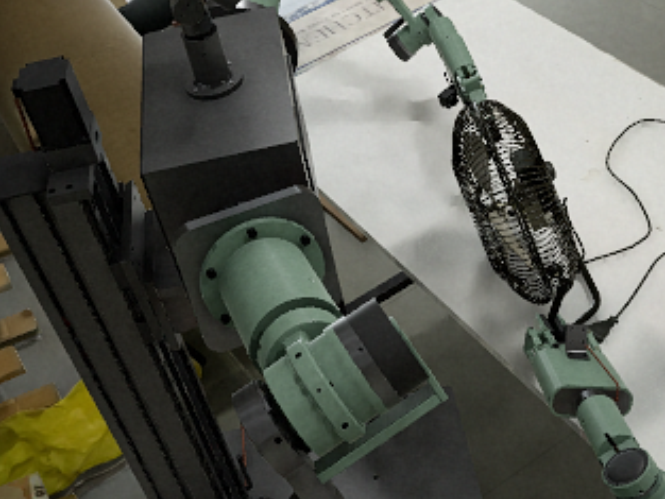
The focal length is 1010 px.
- As seen in the photo, which lies farther from the camera: the black power cord at (602, 325) or the spot at (351, 493)? Answer in JSON.
- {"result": "spot at (351, 493)"}
- Depth ordering question: the spot at (485, 434) in front of the spot at (230, 438) relative to the camera? Answer in JSON.
- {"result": false}
- What's the distance from my viewpoint to the spot at (71, 75)? Give it in meters. Answer in JSON.
- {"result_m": 1.09}
- Are the camera and the spot at (177, 3) separated by more than 0.8 m? Answer in JSON.
- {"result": true}
- The spot at (540, 497) closer than 5 m to the lens? Answer in JSON.
- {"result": true}
- Determine whether the spot at (366, 102) is positioned at a distance of less than 1.2 m from the camera. Answer in JSON.
- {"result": false}
